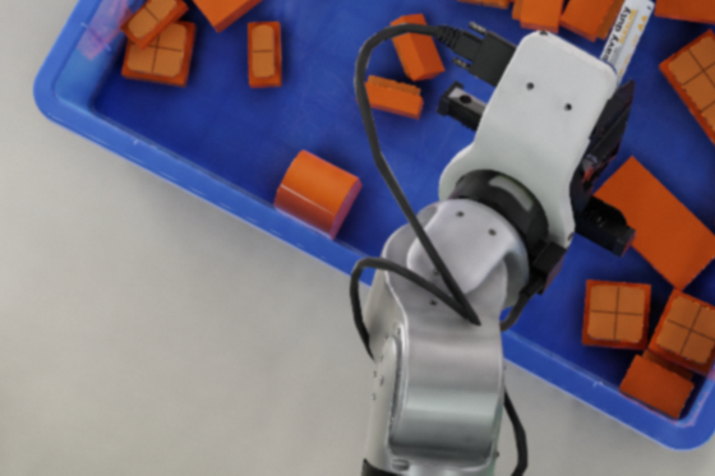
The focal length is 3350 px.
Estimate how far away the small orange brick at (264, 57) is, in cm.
170.1
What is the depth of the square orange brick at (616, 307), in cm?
167.5
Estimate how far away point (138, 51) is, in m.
1.681
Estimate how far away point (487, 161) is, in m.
1.542
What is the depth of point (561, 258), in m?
1.537
